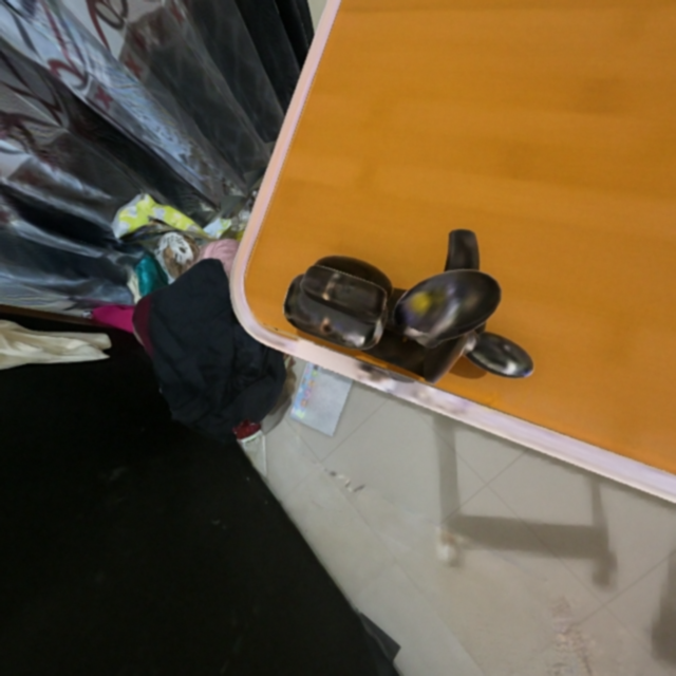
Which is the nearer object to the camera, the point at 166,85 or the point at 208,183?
the point at 166,85

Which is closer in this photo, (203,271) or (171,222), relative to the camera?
(203,271)

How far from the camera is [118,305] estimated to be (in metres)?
0.950

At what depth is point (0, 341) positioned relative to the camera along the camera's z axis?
1.743 feet

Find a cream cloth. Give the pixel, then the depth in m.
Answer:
(24, 340), 0.577 m

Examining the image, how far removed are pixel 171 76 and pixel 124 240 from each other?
0.536 meters

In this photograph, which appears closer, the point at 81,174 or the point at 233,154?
the point at 81,174

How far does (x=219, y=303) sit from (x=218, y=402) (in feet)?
1.077

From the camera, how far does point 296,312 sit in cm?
9.8

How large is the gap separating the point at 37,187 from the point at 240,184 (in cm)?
53.7

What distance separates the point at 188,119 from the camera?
68.4cm

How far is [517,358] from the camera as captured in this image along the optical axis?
0.085 m

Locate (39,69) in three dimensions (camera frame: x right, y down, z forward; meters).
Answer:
(-0.639, -0.576, 0.489)

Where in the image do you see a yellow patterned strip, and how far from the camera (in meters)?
(145, 208), 0.779 meters

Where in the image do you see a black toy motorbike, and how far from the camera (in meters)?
(401,337), 0.116 meters

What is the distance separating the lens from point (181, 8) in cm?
55.5

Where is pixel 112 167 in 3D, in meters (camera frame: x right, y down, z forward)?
(-0.657, -0.497, 0.666)

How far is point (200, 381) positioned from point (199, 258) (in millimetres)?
504

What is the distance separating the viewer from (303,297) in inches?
3.83

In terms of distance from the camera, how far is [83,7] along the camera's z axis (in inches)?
18.20
